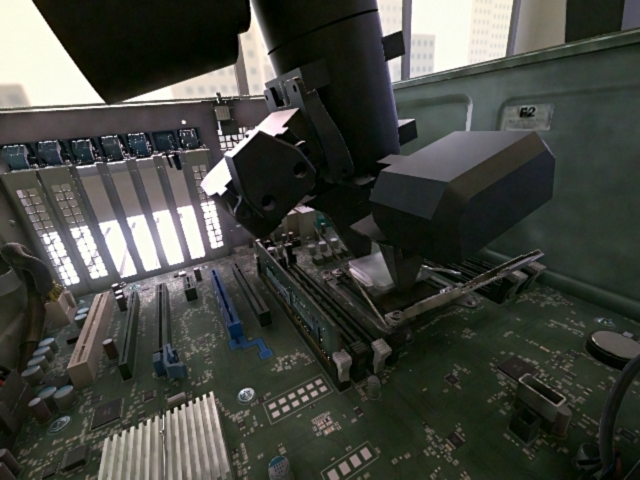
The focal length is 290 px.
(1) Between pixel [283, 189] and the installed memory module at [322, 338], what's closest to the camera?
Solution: pixel [283, 189]
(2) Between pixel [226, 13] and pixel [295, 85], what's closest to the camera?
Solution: pixel [226, 13]
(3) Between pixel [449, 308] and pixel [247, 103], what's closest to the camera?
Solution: pixel [449, 308]
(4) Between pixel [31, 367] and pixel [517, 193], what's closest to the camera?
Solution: pixel [517, 193]
